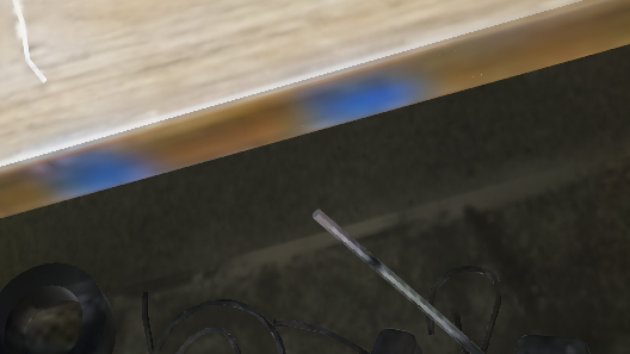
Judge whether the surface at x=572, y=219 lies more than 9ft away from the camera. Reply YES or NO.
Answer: NO
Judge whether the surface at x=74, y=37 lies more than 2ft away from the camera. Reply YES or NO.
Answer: NO
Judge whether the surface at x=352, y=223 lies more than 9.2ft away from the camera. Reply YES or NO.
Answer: NO
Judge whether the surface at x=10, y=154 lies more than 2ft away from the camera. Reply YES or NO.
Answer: NO
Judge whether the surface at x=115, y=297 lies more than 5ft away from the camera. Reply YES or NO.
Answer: NO
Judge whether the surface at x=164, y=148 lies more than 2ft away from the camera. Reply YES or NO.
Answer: NO
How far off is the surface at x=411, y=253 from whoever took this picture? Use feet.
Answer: 4.0
